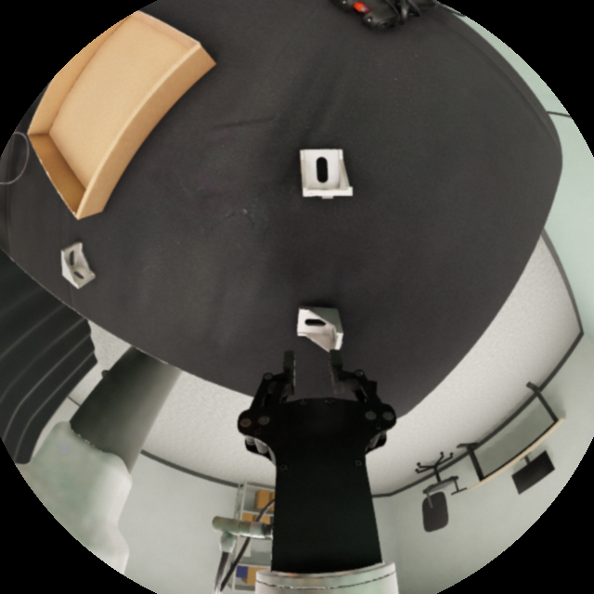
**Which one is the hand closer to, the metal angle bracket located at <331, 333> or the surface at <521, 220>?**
the metal angle bracket located at <331, 333>

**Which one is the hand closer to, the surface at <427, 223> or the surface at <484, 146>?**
the surface at <427, 223>

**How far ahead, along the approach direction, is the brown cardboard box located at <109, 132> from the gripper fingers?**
around 6.1 centimetres

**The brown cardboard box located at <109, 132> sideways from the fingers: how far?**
left: 21.3 centimetres

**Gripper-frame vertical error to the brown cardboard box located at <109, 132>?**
up: 22.3 centimetres

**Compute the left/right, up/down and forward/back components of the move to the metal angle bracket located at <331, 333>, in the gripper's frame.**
right: 2.4 centimetres; down: 1.1 centimetres; forward: 5.5 centimetres

